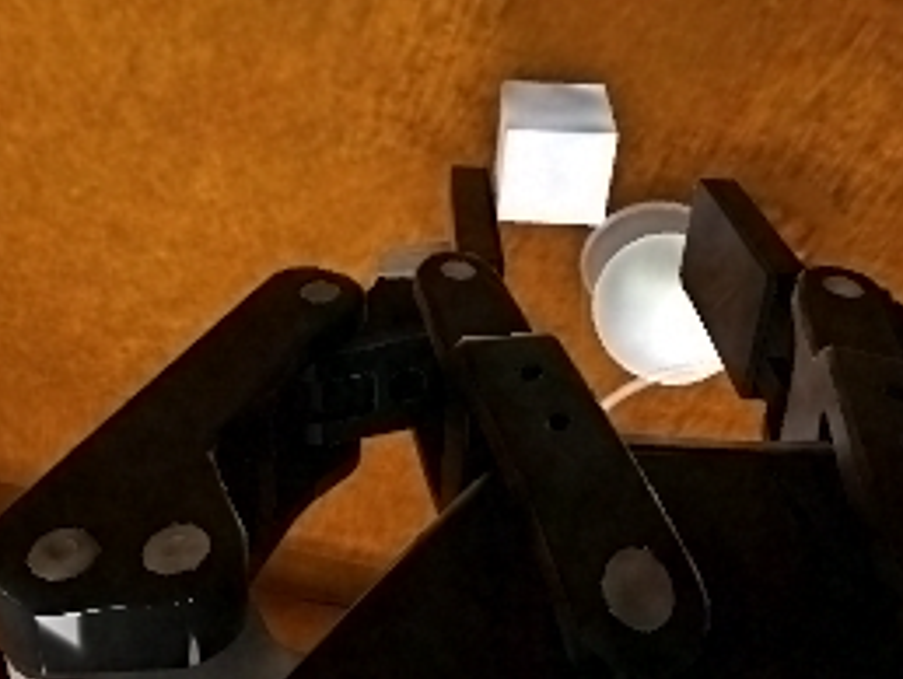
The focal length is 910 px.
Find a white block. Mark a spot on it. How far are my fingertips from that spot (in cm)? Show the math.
Where the fingertips would meet: pixel (588, 216), depth ≈ 16.8 cm
White block: pixel (558, 159), depth ≈ 20.1 cm
Ahead = object depth - fingertip depth = 20.1 - 16.8 = 3.3 cm
Right of the fingertips ≈ 0.1 cm
Down from the fingertips ≈ -1.2 cm
Total distance = √(ahead² + right² + down²) = √(3.3² + 0.1² + (-1.2)²) = 3.5 cm
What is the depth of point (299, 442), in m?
0.126
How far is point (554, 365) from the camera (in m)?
0.095
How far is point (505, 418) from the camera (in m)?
0.087
